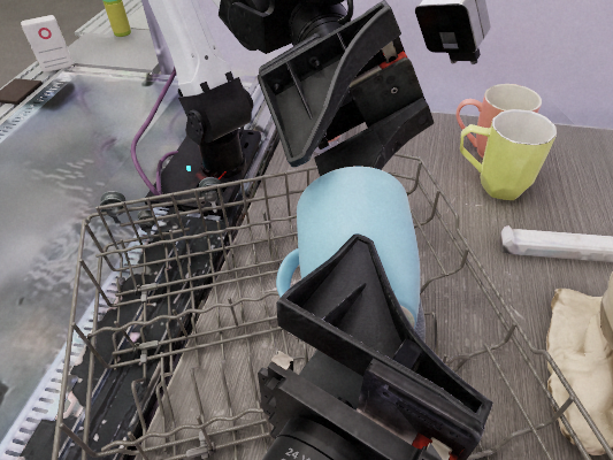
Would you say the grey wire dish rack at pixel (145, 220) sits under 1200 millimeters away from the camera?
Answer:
Yes
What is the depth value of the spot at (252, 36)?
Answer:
It's about 442 millimeters away.
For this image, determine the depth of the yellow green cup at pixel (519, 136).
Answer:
It's about 689 millimeters away.
